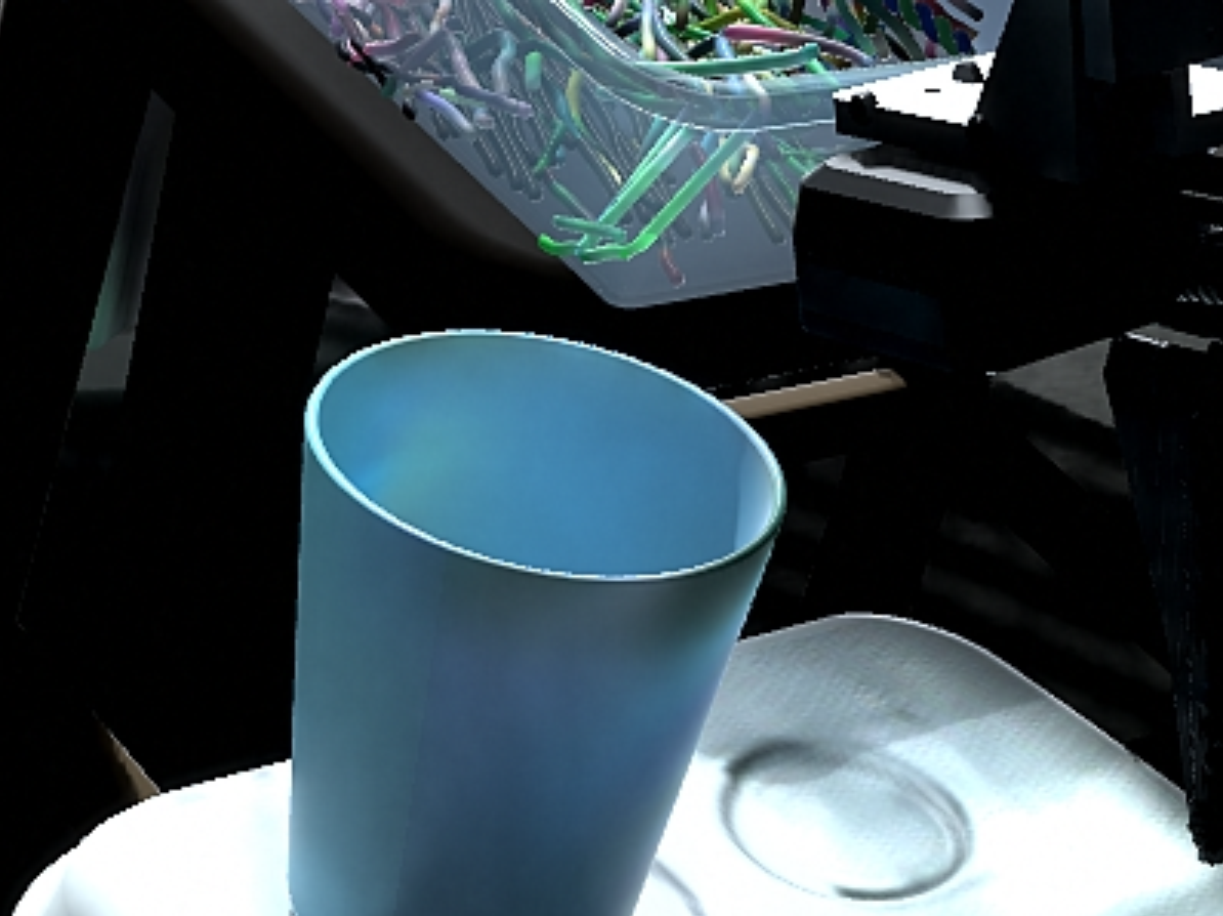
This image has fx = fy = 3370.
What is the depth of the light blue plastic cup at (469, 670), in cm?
51.3
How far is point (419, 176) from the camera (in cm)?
68.1
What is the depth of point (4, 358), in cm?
82.6
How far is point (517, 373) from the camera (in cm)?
54.2
